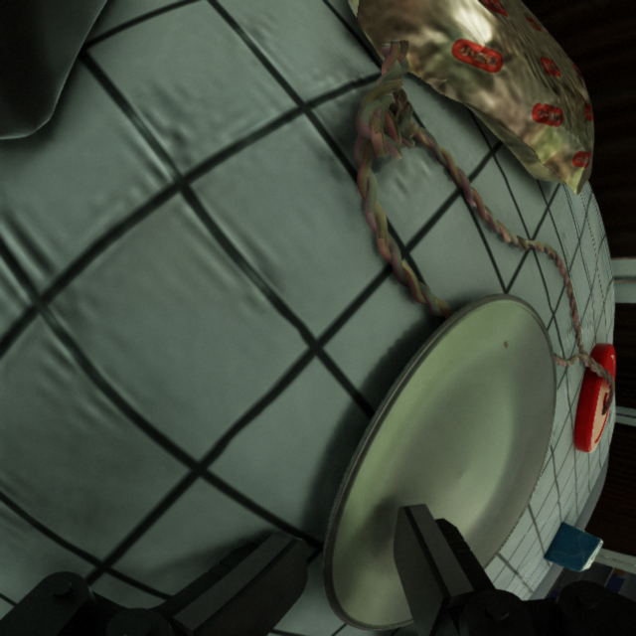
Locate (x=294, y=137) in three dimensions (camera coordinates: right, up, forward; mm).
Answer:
(-5, 42, 68)

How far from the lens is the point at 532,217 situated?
127 millimetres

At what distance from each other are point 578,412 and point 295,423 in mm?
230

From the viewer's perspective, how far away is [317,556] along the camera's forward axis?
7.7cm

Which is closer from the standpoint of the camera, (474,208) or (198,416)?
(198,416)

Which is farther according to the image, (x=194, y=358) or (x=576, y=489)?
(x=576, y=489)

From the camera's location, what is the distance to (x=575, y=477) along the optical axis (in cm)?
22.1

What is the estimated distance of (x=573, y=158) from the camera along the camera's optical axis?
9.7 cm

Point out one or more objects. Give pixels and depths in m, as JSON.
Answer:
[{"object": "blue cookie box", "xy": [568, 544], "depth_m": 0.203}]

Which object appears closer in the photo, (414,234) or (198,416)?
(198,416)

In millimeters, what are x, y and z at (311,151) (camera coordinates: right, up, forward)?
(-2, 39, 70)

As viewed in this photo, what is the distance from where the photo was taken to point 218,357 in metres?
0.063

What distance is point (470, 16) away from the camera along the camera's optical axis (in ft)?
0.199

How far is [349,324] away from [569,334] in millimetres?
166

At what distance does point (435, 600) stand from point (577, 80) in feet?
0.618

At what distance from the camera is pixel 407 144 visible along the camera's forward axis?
68 mm

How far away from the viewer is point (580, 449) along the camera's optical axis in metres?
0.188

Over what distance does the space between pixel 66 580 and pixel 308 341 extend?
0.075 m
